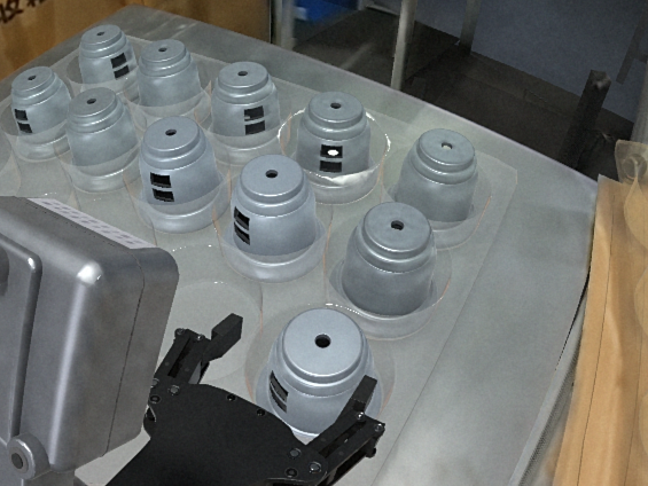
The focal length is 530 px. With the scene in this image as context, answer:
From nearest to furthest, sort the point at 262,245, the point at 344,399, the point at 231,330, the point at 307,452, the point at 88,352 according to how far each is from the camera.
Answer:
the point at 88,352 < the point at 307,452 < the point at 231,330 < the point at 344,399 < the point at 262,245

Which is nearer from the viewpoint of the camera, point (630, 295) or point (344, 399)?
point (344, 399)

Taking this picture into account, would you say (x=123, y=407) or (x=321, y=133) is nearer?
(x=123, y=407)

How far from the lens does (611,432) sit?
1.063ft

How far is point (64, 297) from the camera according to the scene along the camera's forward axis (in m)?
0.076

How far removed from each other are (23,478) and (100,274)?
0.136 ft

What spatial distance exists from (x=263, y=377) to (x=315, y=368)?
85mm

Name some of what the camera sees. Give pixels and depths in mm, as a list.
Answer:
- brown cardboard sheet (619, 315): 388 mm

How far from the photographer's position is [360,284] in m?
0.391

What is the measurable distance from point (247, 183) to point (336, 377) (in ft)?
0.556

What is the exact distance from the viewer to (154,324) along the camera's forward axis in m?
0.094

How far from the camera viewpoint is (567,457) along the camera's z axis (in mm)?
316

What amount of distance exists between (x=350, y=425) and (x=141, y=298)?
0.166 meters

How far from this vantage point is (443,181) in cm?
43.3

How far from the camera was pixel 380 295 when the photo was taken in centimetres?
38.7

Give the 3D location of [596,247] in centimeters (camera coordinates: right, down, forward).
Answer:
(24.5, 0.2, 43.8)

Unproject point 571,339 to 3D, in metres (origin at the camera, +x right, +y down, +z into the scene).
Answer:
(0.231, 0.089, 0.457)

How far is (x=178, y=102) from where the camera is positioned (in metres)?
0.552
